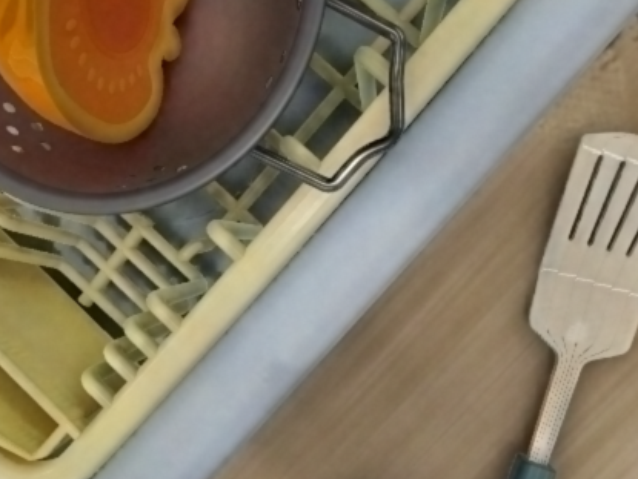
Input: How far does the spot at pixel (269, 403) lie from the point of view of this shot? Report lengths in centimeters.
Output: 12.9 centimeters.
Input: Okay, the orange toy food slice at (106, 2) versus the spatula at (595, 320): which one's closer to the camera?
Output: The orange toy food slice.
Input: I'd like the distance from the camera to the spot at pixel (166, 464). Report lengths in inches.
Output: 5.2 inches.
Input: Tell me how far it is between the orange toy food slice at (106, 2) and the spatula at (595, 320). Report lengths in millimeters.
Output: 174 millimeters.
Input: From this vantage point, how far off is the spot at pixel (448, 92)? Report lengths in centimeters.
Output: 12.6 centimeters.
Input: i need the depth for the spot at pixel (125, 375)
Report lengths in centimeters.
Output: 12.9 centimeters.
